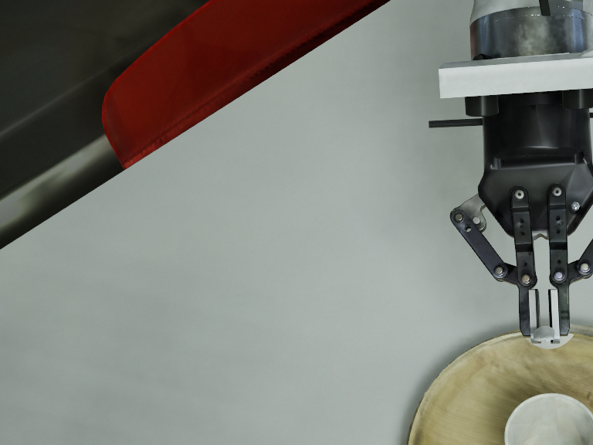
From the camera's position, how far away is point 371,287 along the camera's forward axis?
1.25m

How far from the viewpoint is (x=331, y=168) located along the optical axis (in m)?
1.34

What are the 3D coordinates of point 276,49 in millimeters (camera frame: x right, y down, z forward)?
(-25, -214, 1599)

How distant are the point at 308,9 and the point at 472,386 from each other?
24.62 inches

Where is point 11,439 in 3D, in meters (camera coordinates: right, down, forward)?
(-0.268, 0.203, 1.217)

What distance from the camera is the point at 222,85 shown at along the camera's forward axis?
157.2cm

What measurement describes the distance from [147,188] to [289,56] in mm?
337

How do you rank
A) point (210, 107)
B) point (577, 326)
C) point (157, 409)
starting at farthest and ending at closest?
1. point (210, 107)
2. point (157, 409)
3. point (577, 326)

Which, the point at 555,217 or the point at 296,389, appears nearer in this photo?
the point at 555,217

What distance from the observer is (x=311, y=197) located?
1.32 metres

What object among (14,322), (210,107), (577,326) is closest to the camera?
(577,326)

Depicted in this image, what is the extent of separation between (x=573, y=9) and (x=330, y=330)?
457 millimetres

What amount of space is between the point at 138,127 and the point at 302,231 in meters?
0.29

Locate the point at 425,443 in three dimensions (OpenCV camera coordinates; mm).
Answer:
(110, 189, 1097)

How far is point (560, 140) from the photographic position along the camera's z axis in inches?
34.18

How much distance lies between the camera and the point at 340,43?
4.739 feet

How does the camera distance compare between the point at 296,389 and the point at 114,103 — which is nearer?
the point at 296,389

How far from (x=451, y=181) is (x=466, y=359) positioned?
0.24 meters

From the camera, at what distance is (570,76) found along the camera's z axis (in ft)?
2.65

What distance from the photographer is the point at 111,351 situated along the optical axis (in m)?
1.25

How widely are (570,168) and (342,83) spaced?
1.815ft

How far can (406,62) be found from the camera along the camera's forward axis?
1.41 meters

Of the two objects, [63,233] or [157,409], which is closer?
[157,409]
